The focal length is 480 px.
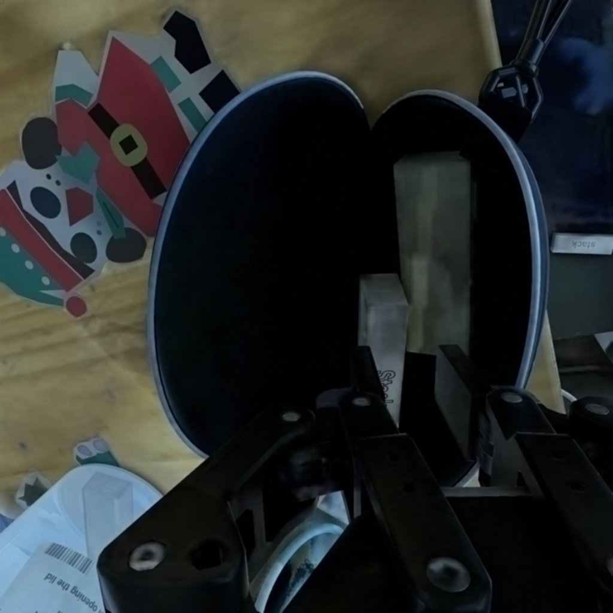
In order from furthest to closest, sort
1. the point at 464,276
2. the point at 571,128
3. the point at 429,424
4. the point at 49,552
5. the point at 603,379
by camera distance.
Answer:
1. the point at 603,379
2. the point at 571,128
3. the point at 49,552
4. the point at 429,424
5. the point at 464,276

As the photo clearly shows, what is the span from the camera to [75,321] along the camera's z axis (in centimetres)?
25.3

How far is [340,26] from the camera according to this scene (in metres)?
0.168

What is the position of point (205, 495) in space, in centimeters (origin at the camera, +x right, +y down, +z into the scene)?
(-1.9, 3.6, 9.0)

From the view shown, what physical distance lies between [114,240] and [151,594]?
0.184 m

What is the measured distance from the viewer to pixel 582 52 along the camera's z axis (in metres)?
0.594

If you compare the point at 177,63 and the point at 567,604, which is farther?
the point at 177,63

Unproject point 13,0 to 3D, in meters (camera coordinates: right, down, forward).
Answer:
(-0.116, -0.122, 0.190)

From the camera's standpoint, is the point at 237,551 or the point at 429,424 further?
the point at 429,424

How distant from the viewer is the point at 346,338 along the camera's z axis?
0.202m

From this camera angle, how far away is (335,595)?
0.237 feet

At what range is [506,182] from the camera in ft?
0.516

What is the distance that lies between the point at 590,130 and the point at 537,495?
68.5 cm

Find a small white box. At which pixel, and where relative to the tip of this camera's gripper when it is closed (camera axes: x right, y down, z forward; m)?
(564, 245), offset (0.331, -0.110, 0.510)

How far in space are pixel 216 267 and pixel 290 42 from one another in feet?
0.293

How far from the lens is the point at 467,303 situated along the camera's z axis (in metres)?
0.171

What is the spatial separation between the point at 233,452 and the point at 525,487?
6.0cm

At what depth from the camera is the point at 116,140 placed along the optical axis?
0.205 m
